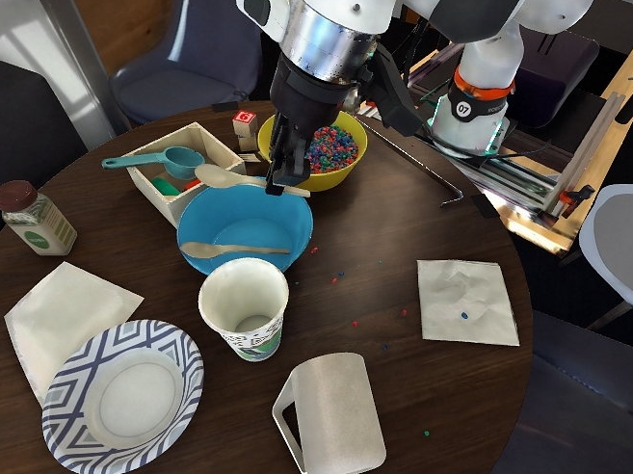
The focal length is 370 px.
Let's figure out how wide the white napkin at (480, 293) is.
[A] 12.3 cm
[B] 22.4 cm
=> A
In the real world, how wide is the paper cup?
[A] 5.3 cm
[B] 19.2 cm
[C] 10.1 cm
=> C
Find the depth of the paper cup.
[A] 10.8 cm
[B] 22.4 cm
[C] 5.2 cm
[D] 46.4 cm
=> D
